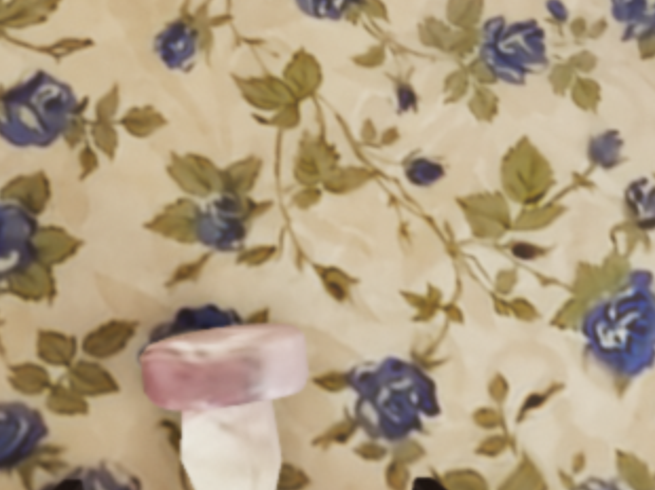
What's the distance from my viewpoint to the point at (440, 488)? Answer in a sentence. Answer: The range from the camera to the point at (440, 488) is 3.8 in.
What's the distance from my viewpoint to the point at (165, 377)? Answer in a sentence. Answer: The range from the camera to the point at (165, 377) is 4.5 in.
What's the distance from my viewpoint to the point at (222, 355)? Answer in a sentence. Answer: The range from the camera to the point at (222, 355) is 4.4 in.
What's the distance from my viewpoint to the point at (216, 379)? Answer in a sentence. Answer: The range from the camera to the point at (216, 379) is 4.4 in.
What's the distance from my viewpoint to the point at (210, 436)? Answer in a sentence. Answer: The range from the camera to the point at (210, 436) is 4.7 in.
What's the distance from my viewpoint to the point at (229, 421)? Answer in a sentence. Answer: The range from the camera to the point at (229, 421) is 4.7 in.
